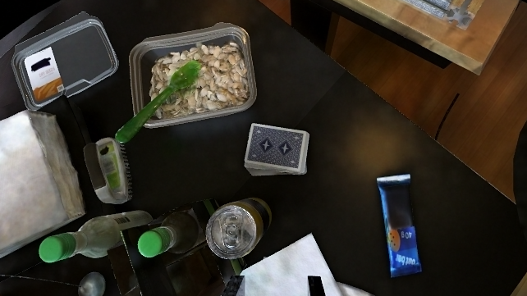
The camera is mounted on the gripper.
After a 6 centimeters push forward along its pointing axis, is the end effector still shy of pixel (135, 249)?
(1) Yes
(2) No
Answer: 1
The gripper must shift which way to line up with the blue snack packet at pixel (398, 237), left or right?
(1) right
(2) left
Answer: 1
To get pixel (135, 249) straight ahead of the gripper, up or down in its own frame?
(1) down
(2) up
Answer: 1
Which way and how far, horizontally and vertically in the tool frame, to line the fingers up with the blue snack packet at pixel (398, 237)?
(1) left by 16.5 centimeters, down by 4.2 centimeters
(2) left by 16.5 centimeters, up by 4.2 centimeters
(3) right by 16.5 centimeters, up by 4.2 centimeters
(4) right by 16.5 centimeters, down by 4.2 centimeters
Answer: 4
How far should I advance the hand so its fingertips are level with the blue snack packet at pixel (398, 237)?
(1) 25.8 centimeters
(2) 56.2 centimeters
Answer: 1
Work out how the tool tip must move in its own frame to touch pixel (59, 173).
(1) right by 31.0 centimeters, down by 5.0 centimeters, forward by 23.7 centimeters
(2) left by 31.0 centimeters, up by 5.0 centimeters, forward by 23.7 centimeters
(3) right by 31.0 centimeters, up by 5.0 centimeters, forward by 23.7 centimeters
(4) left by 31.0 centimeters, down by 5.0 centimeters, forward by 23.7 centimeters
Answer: 2
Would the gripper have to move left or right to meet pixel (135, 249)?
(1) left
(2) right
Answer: 1
